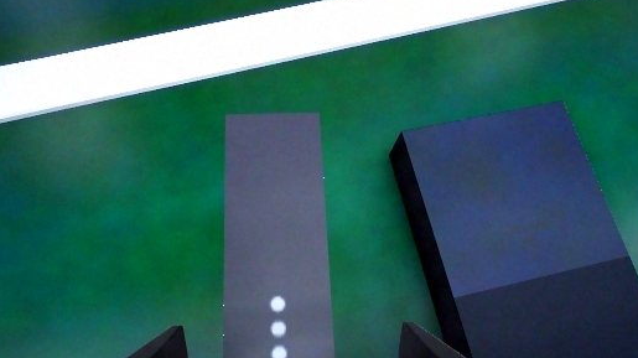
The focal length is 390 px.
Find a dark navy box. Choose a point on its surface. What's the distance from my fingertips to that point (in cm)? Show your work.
Where the fingertips would meet: pixel (294, 339), depth ≈ 11.7 cm
Dark navy box: pixel (494, 265), depth ≈ 21.3 cm
Ahead = object depth - fingertip depth = 21.3 - 11.7 = 9.6 cm
Right of the fingertips ≈ 10.6 cm
Down from the fingertips ≈ -1.3 cm
Total distance = √(ahead² + right² + down²) = √(9.6² + 10.6² + (-1.3)²) = 14.4 cm
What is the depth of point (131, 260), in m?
0.237
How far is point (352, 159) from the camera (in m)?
0.261
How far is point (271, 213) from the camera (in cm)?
13.3
